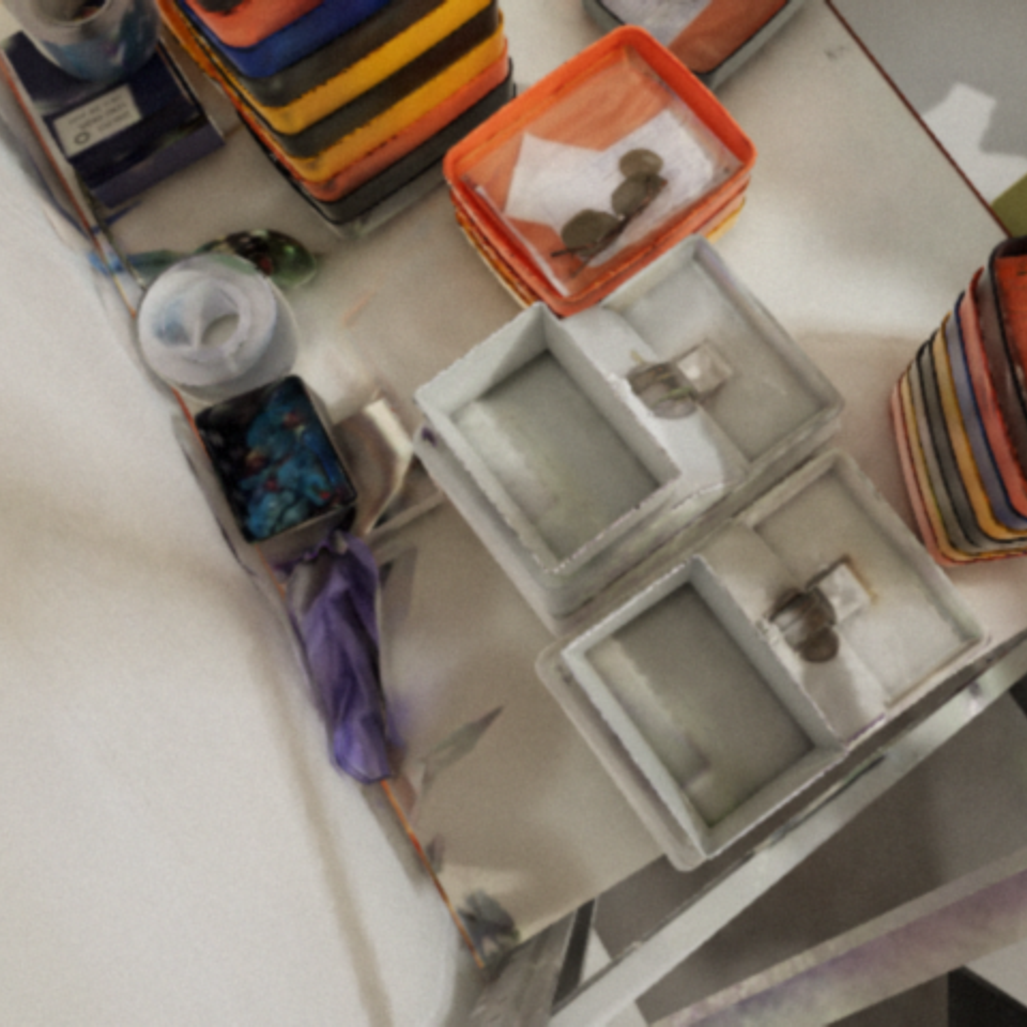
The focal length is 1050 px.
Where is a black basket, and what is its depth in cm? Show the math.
Pixel: (283, 392)
Endpoints: (218, 483), (335, 433)
Apparent size = √((335 - 218)² + (483 - 433)²) = 127 px
Real size ≈ 10.7 cm
Depth = focal length × real size / apparent size = 1050 × 10.7 / 127 = 88.5 cm
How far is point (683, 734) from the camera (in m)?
0.73
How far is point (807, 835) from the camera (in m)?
0.76
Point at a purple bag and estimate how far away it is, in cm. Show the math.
Pixel: (339, 608)
Endpoints: (328, 535), (344, 772)
Apparent size = √((344 - 328)² + (772 - 535)²) = 238 px
Real size ≈ 20.2 cm
Depth = focal length × real size / apparent size = 1050 × 20.2 / 238 = 89.1 cm
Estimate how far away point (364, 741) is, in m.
0.83
